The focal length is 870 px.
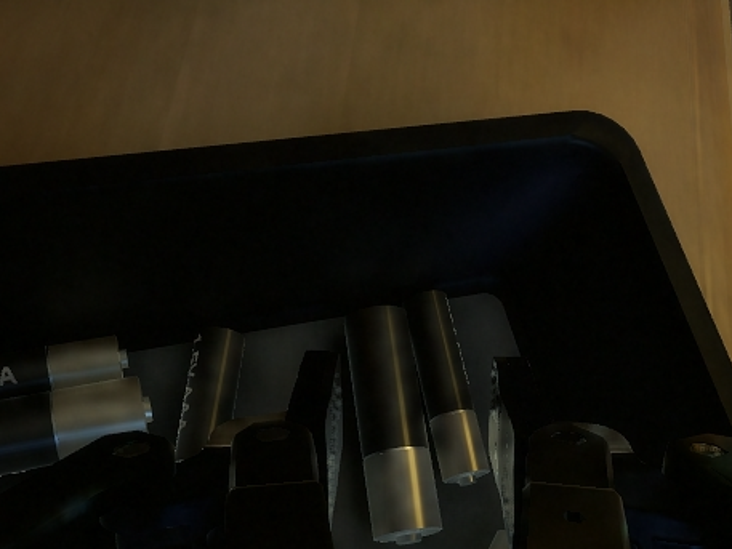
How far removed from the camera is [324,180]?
16.4cm

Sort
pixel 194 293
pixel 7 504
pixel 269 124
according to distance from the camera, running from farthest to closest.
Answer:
pixel 269 124
pixel 194 293
pixel 7 504

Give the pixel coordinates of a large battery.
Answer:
(396, 447)

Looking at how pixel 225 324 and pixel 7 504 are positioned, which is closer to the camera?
pixel 7 504

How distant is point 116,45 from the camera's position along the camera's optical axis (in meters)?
0.223

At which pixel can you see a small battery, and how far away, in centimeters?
[430,343], 19.1 centimeters

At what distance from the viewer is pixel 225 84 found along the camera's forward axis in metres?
0.225

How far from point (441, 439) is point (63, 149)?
110 millimetres

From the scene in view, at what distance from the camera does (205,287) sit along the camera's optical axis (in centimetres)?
18.2

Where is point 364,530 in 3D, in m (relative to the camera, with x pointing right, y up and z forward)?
(0.000, -0.053, 0.181)

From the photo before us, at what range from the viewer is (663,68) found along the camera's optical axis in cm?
25.9

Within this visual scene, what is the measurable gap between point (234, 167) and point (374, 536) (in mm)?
78

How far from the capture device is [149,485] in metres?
0.120

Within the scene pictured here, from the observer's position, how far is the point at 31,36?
0.719ft

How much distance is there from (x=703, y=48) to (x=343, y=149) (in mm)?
156

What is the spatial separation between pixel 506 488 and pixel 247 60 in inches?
5.38

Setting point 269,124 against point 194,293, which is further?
point 269,124

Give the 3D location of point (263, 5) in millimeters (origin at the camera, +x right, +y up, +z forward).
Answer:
(-28, 73, 238)

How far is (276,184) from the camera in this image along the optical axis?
16.2 centimetres
